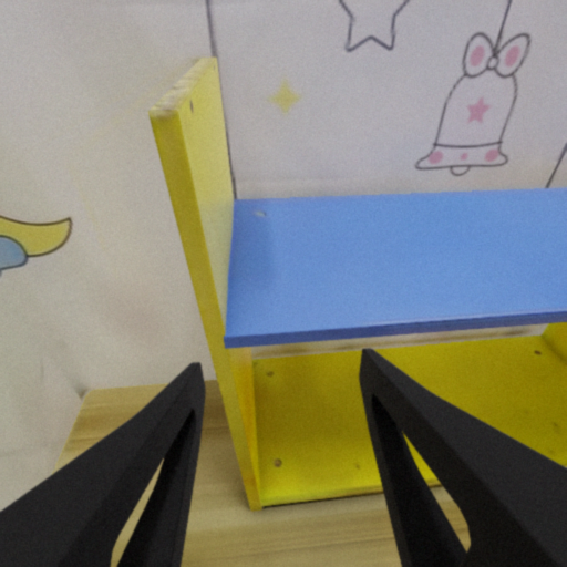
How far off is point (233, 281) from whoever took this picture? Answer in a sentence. Along the camera's viewing axis, point (233, 281) is 271 millimetres out.
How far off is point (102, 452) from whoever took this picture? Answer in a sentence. Along the camera's viewing axis, point (102, 452) is 65 millimetres out.
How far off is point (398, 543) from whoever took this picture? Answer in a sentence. Along the camera's viewing axis, point (398, 543) is 87 millimetres out.
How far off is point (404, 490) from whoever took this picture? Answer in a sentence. Along the camera's viewing axis, point (404, 490) is 88 millimetres out.
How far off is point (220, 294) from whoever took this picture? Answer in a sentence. Along the camera's viewing axis, point (220, 294) is 225 millimetres out.
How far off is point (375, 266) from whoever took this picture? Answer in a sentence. Along the camera's viewing axis, point (375, 266) is 288 millimetres out.
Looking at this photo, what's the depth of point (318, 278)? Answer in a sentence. From the viewpoint of this photo, point (318, 278) is 275 millimetres away.
